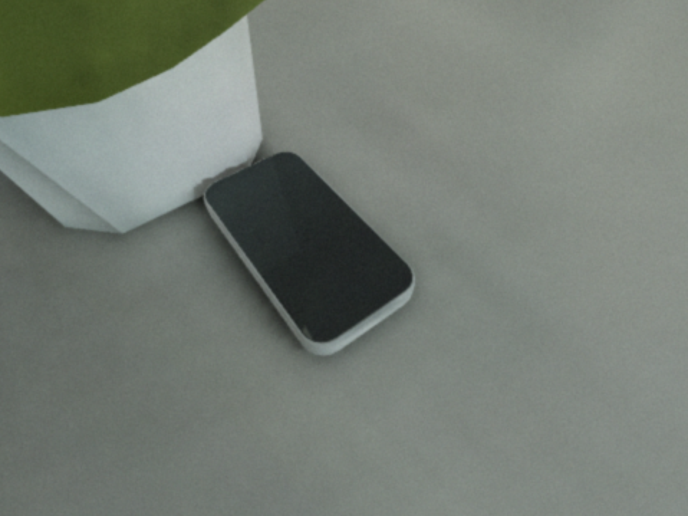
Q: I'm wondering how far the small black slab located at (364, 285) is from pixel (484, 441).
Options: 152 millimeters | 81 millimeters
A: 81 millimeters
Q: I'm wondering how far pixel (287, 314) is from pixel (424, 219).
Options: 97 millimeters | 207 millimeters | 46 millimeters
A: 97 millimeters
Q: I'm wondering how far pixel (563, 383) is from pixel (277, 437).
Options: 123 millimeters | 228 millimeters | 36 millimeters | 66 millimeters
A: 123 millimeters
Q: I'm wondering how far pixel (501, 512) is from pixel (194, 170).
Options: 72 millimeters | 214 millimeters | 124 millimeters
A: 214 millimeters
Q: Tell me if pixel (287, 314) is farther away than pixel (424, 219).
Options: No | Yes
A: No
Q: From this vantage point, how far off is the small black slab located at (364, 285)?
Options: 109 millimeters | 176 millimeters | 67 millimeters | 42 millimeters
A: 176 millimeters
Q: Answer this for the image: pixel (194, 170) closer to the camera than pixel (277, 437)?
Options: No | Yes
A: No
